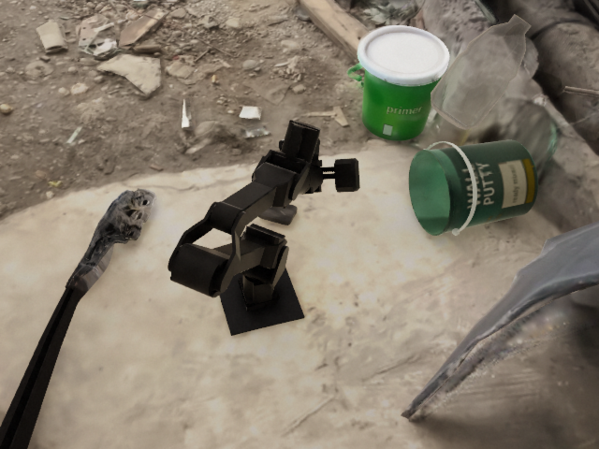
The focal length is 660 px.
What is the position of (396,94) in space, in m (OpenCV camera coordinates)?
(0.226, -0.302, 1.529)

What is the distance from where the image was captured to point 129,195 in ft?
4.590

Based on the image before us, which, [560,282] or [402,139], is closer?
[560,282]

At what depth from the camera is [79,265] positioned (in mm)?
1211

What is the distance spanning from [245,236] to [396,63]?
2.108 ft

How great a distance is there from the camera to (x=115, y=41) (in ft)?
6.243

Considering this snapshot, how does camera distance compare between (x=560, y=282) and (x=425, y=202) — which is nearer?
(x=560, y=282)

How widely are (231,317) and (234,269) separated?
31.1 cm

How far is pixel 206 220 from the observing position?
0.923 metres

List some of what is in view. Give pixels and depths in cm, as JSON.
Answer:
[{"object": "blue-grey panel", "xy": [571, 254], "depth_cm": 92.8}, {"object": "dark green pail", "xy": [441, 177], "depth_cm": 143.8}, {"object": "flat brown slab", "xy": [130, 33], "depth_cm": 192.6}]

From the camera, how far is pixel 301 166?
3.653 ft

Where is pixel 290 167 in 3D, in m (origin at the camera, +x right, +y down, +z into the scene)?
(-0.015, -0.096, 1.115)

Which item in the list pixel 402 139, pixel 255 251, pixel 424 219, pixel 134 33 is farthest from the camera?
pixel 134 33

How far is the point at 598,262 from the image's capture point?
0.882 metres

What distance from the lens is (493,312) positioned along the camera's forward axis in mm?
971

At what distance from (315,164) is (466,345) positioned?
0.431m

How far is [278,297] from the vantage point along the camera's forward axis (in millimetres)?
1216

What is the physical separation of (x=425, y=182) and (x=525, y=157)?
0.708 ft
